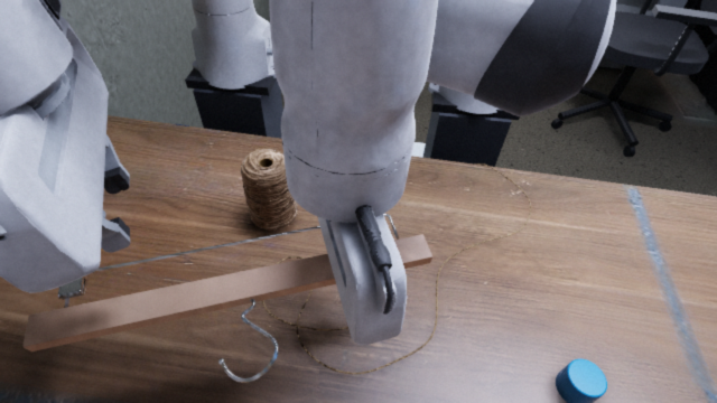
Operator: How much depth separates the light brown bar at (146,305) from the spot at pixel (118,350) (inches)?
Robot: about 4.8 inches
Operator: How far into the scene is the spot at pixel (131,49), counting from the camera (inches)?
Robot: about 50.7 inches
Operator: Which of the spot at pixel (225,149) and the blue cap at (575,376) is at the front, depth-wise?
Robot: the blue cap at (575,376)
